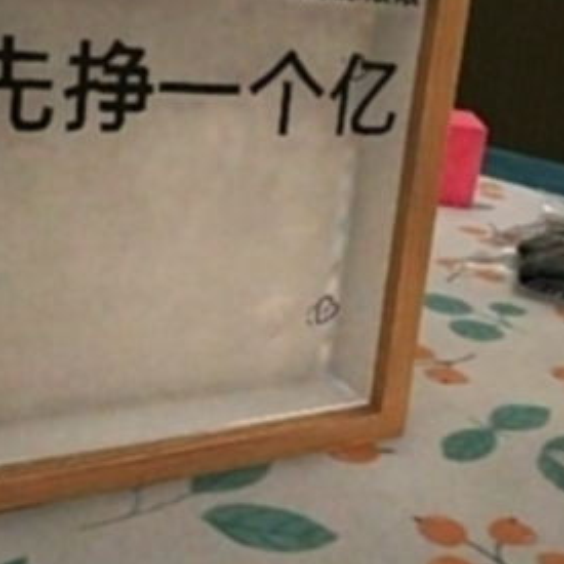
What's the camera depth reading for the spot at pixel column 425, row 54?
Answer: That's 39.7cm.
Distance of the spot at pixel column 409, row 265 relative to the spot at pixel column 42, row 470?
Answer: They're about 16.2cm apart.
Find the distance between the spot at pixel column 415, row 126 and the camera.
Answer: The depth is 40.7cm.
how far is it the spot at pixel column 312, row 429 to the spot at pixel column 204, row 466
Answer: I get 4.8cm.
